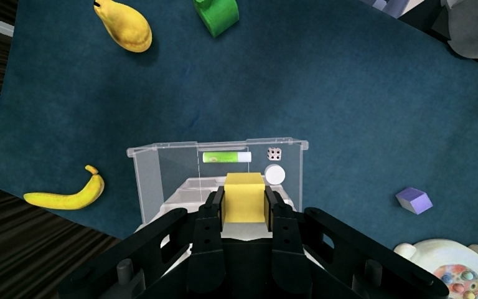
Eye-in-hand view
vertical error from the tool axis to the yellow pear at <129, 20>, wrist view: Up by 240 mm.
range to the yellow banana at <71, 200> from gripper tips: 440 mm.
TCP to the purple cube at <419, 205> along tool axis: 202 mm.
the purple cube at <419, 205> left/right of gripper: Right.
